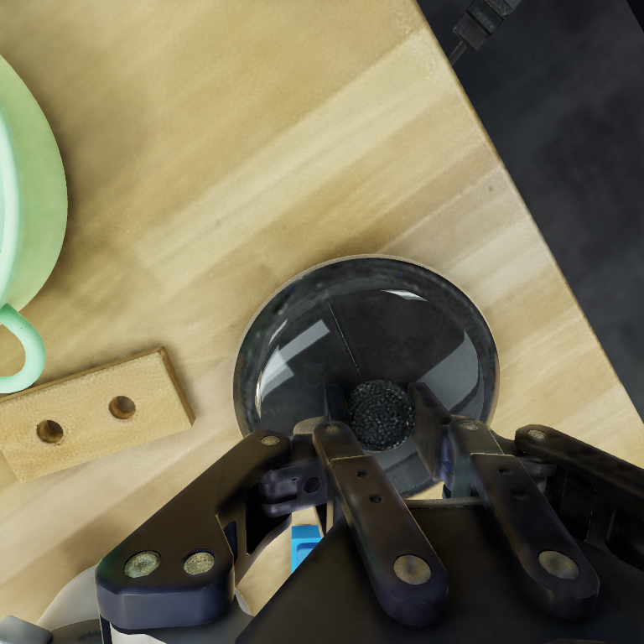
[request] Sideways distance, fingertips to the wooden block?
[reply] 0.129 m to the left
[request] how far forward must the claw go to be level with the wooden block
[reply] 0.028 m
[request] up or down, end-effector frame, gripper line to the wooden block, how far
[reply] 0.025 m down
